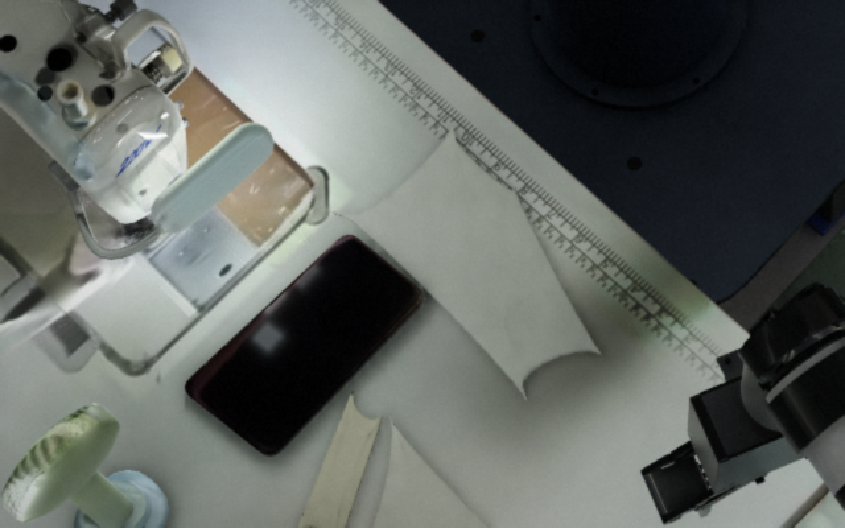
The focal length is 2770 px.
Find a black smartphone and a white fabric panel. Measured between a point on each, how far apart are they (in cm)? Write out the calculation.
Black smartphone: pixel (300, 380), depth ≈ 183.2 cm
White fabric panel: pixel (490, 231), depth ≈ 186.0 cm
Gap in the image plane ≈ 16.1 cm
Depth gap = 186.0 - 183.2 = 2.8 cm
Total distance = √(gap in the image plane² + depth gap²) = √(16.1² + 2.8²) = 16.3 cm
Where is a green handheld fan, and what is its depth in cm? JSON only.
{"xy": [131, 503], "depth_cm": 180.0}
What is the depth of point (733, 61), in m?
2.43
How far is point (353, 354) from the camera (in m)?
1.83
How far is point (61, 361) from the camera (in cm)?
186.8
